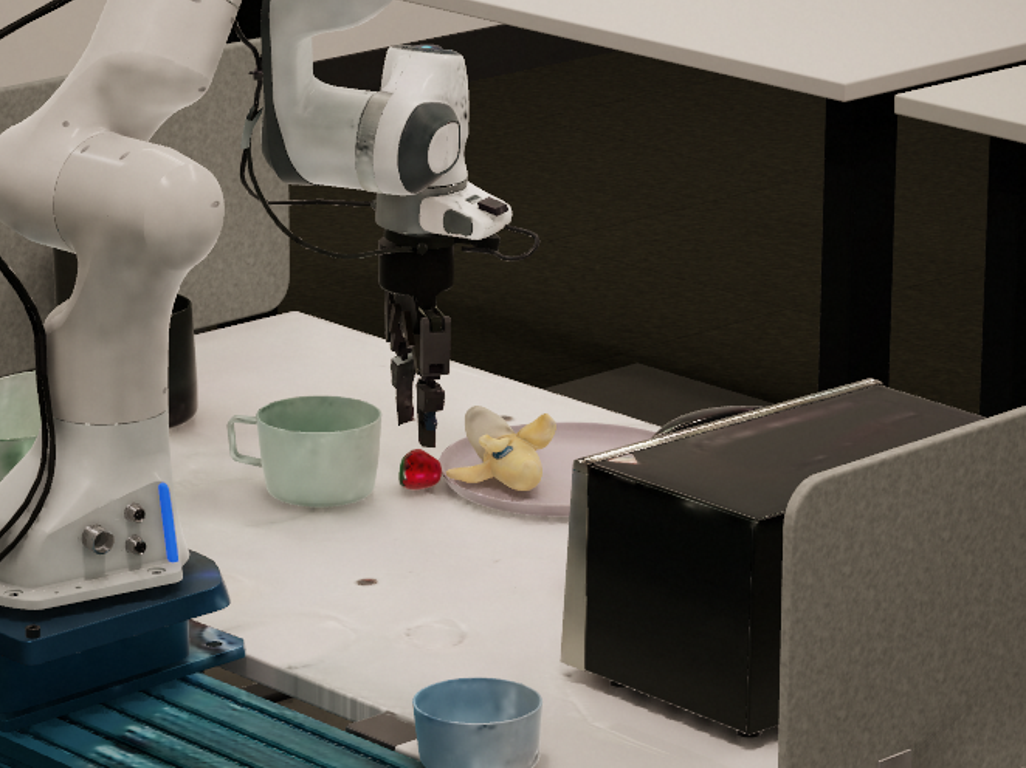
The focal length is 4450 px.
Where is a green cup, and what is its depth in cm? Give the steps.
Position in the image: (327, 452)
Edges: (229, 451), (379, 451)
Apparent size = 379 - 229 = 150 px
Real size ≈ 15.5 cm
Depth = focal length · real size / apparent size = 4450 · 15.5 / 150 = 459.8 cm
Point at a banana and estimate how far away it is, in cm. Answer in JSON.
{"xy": [510, 465], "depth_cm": 444.1}
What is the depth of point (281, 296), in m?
5.110
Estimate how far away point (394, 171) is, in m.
4.251
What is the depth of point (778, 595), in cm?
378.4
